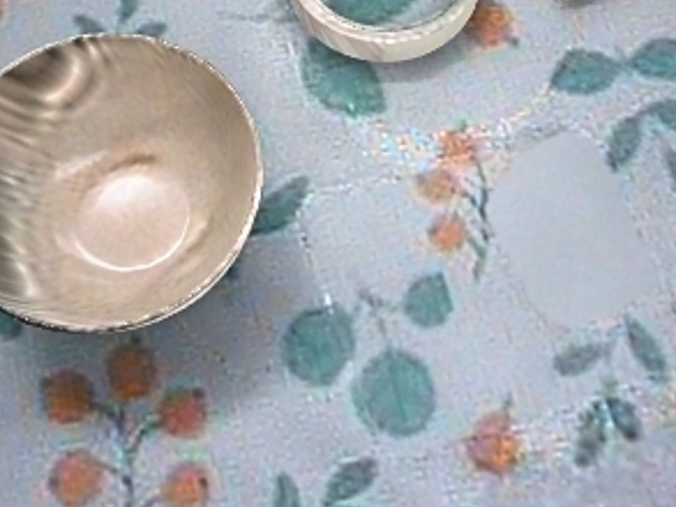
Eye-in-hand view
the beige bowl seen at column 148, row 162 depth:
40.9 cm.
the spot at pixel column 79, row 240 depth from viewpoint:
40.1 cm.
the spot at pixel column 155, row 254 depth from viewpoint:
39.9 cm.
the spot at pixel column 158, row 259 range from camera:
39.8 cm.
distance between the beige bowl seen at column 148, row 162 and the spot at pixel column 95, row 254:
4.5 cm.
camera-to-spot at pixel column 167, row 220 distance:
40.3 cm.
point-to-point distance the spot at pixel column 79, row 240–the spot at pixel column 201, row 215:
5.1 cm.
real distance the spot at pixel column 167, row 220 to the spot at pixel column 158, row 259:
1.7 cm.
